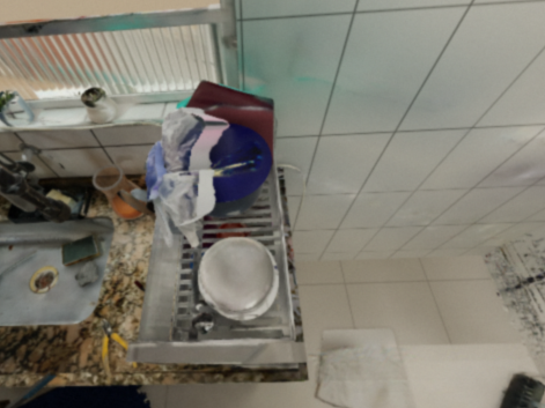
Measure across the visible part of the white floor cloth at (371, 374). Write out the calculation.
Physical size ≈ 40.5 cm
Endpoints: (318, 376), (403, 373)
Size in the image = √((403 − 318)² + (376 − 373)²) = 85 px
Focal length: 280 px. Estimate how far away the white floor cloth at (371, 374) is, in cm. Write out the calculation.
Depth = focal length × physical size ÷ size in the image = 280 × 40.5 ÷ 85 = 133.4 cm
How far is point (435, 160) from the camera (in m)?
0.85
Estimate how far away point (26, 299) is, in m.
0.88
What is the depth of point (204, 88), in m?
0.53
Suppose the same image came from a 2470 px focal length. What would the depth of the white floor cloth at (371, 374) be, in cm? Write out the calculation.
Depth = focal length × physical size ÷ size in the image = 2470 × 40.5 ÷ 85 = 1176.9 cm
